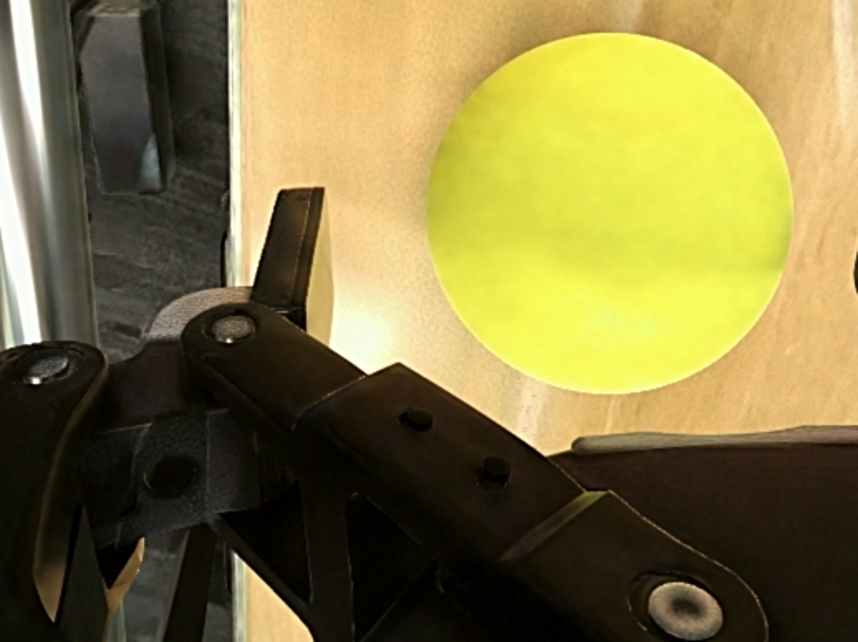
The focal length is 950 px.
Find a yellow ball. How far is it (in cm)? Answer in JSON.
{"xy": [633, 187], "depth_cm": 13.0}
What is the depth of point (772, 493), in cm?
8.3
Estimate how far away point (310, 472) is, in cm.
8.6
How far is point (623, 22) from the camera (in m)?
0.174
